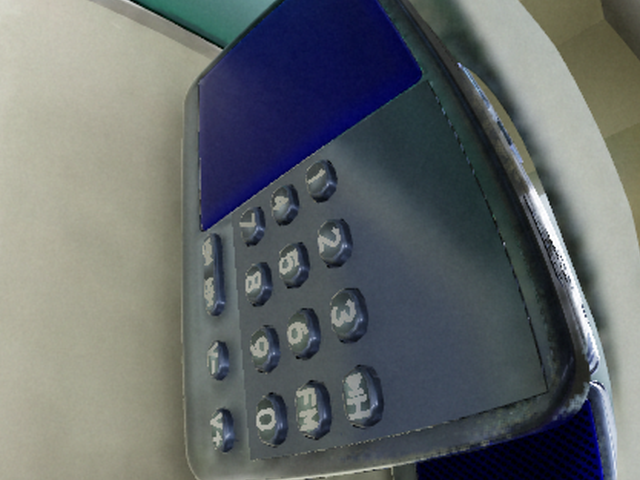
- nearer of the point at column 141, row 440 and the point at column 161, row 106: point at column 141, row 440
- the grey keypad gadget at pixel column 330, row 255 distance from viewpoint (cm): 6.2
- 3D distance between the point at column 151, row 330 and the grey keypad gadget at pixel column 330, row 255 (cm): 4.4
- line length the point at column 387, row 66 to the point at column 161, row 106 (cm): 7.5
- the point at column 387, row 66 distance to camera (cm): 6.9
